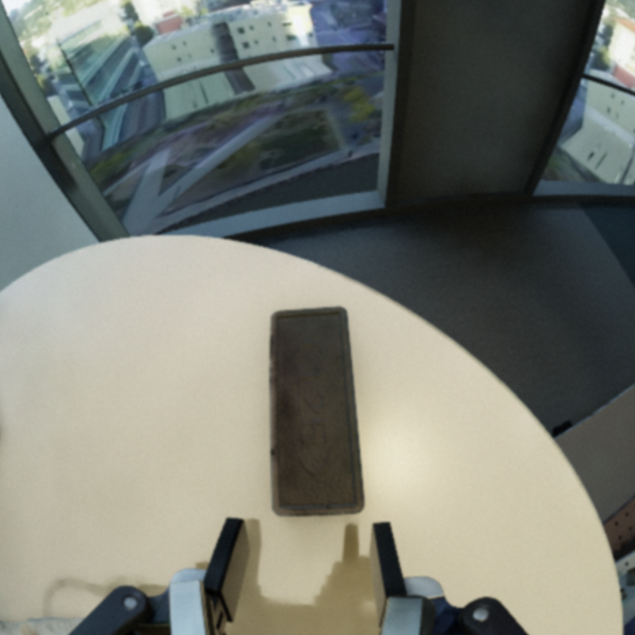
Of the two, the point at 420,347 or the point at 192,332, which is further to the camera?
the point at 192,332

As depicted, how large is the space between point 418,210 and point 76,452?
1877mm

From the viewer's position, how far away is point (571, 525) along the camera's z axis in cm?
14.9

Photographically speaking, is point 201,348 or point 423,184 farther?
point 423,184

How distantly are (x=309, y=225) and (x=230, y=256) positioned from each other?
5.010 feet

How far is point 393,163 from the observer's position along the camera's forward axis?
1.47m

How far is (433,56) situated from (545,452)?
4.811 feet

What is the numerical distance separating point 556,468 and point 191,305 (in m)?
0.30

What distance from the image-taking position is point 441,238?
168.4 centimetres

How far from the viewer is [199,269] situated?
27.6cm

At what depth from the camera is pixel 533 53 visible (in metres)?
0.96

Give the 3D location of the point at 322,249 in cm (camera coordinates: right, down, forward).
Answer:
(2.7, -34.9, 169.3)

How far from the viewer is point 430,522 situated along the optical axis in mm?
168

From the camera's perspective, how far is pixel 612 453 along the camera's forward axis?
13.04 inches

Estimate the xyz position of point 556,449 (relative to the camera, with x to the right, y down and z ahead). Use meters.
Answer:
(0.166, 0.091, 0.178)

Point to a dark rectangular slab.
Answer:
(322, 371)

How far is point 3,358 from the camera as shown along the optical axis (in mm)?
251

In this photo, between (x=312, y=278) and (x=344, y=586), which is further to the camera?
(x=312, y=278)
